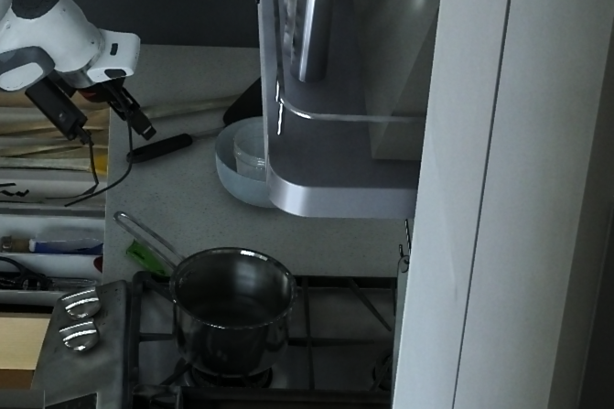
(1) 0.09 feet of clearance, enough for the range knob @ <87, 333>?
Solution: no
